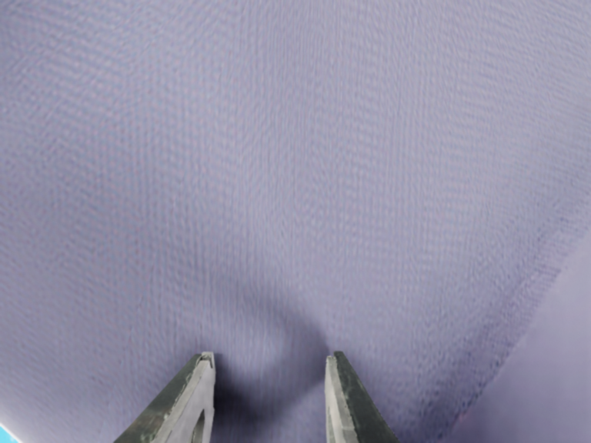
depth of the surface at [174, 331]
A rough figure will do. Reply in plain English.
Relative to the camera, the surface at [174, 331] sits at a depth of 10 centimeters.

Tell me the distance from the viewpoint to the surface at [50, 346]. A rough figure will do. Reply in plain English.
The surface at [50, 346] has a depth from the camera of 11 centimeters.

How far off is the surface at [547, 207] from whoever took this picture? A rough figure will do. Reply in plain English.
The estimated depth of the surface at [547, 207] from the camera is 13 centimeters.

